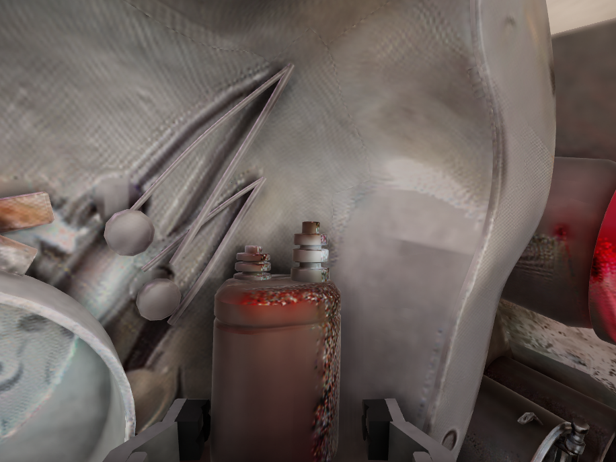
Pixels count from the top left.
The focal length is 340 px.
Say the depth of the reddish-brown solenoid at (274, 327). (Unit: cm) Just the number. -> 13
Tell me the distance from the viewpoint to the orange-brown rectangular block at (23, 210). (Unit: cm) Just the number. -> 12
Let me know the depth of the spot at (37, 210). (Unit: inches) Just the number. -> 5
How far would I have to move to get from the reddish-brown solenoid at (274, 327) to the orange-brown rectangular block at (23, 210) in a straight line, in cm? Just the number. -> 10
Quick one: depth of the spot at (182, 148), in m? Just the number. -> 0.16
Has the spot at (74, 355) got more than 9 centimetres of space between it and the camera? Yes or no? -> yes
